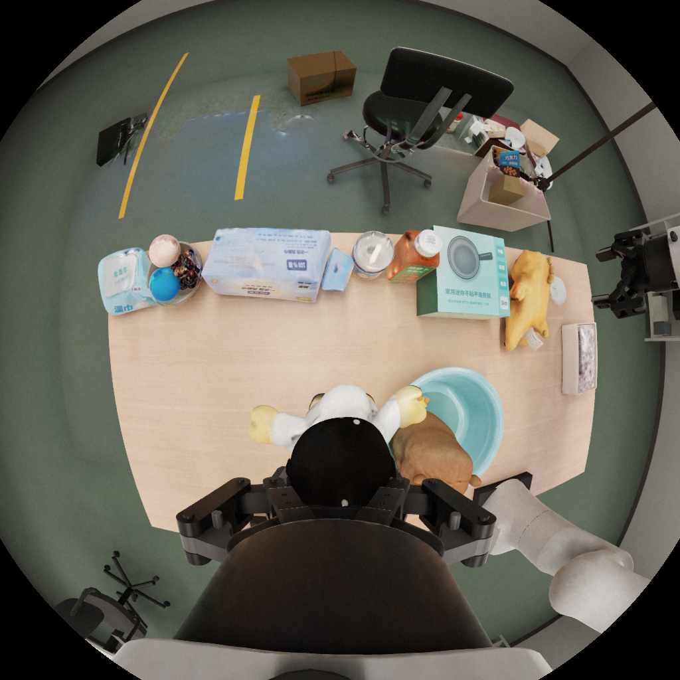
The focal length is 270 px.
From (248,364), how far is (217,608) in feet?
1.53

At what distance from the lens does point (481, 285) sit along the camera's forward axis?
41.6 centimetres

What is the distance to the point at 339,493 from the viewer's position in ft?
0.43

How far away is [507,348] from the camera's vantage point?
0.49 metres

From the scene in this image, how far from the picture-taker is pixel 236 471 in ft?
1.54

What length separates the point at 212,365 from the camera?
1.531ft

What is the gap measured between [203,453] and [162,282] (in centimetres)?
33.3

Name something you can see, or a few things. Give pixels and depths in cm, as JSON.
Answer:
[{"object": "yellow animal toy", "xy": [527, 315], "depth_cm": 43.4}, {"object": "blue tissue pack", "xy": [287, 259], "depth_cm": 39.0}, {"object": "light blue wet wipes pack", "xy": [117, 295], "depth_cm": 40.8}, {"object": "swivel chair", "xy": [410, 127], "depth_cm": 73.0}]

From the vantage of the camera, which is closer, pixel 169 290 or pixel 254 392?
pixel 169 290

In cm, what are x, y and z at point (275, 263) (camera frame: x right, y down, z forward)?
(-9.7, -11.4, 38.9)

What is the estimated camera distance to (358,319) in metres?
0.49

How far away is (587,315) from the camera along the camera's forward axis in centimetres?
55.4

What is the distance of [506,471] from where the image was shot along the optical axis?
523 millimetres

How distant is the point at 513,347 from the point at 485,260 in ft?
0.63

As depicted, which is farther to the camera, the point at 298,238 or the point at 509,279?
the point at 509,279

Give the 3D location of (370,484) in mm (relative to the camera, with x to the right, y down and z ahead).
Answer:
(17, 79, 134)

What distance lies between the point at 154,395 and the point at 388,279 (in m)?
0.52

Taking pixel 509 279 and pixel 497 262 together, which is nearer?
pixel 497 262
